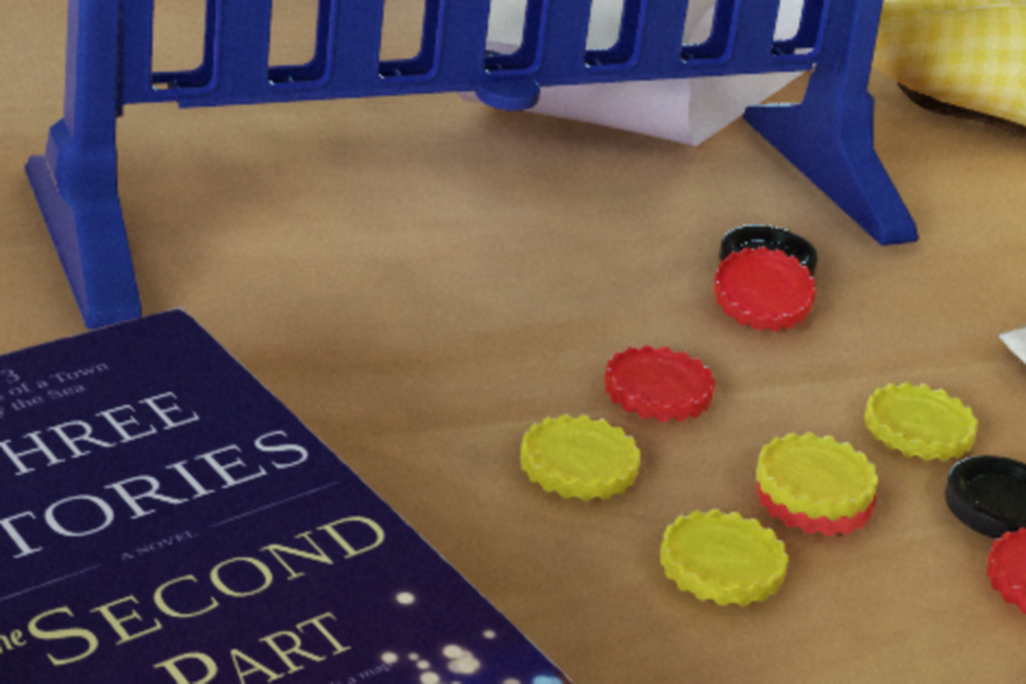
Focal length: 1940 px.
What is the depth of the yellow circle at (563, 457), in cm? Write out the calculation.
True size: about 3.2 cm
Endpoints: (521, 457), (639, 457)
Size in pixels = 639 - 521 = 118 px
Depth = focal length * true size / size in pixels = 1940 * 3.2 / 118 = 52.6 cm
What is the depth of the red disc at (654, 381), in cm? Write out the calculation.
True size: about 3.1 cm
Endpoints: (605, 371), (714, 395)
Size in pixels = sqrt((714 - 605)^2 + (395 - 371)^2) = 112 px
Depth = focal length * true size / size in pixels = 1940 * 3.1 / 112 = 53.7 cm
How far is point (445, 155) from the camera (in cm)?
67.3
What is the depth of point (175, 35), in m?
0.73
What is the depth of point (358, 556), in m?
0.43
